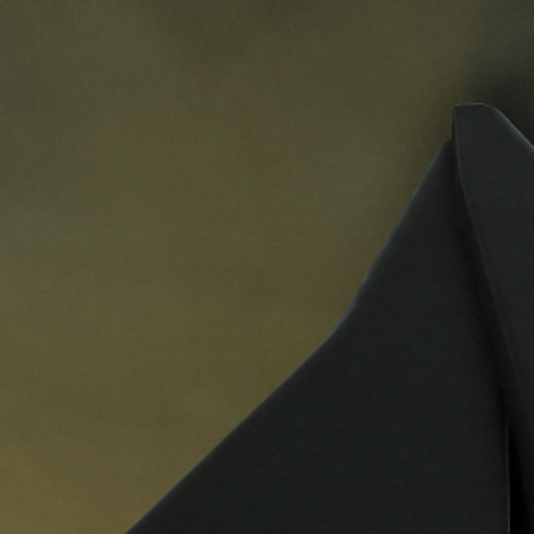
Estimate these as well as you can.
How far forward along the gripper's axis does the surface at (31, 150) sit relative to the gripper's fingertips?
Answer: 0.020 m
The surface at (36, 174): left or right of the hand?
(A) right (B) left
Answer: B
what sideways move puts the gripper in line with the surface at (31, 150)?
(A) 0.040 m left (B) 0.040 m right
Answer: A
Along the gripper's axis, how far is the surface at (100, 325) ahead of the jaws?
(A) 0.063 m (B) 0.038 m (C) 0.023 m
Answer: C
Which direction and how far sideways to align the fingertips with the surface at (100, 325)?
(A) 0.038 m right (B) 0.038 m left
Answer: B
